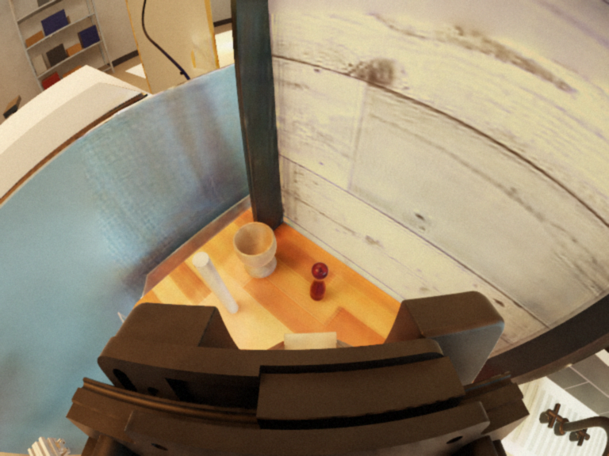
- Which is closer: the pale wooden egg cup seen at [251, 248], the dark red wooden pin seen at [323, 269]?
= dark red wooden pin
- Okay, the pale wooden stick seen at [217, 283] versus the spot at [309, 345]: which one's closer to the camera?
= spot at [309, 345]
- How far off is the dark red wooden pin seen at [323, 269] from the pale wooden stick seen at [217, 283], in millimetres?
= 100
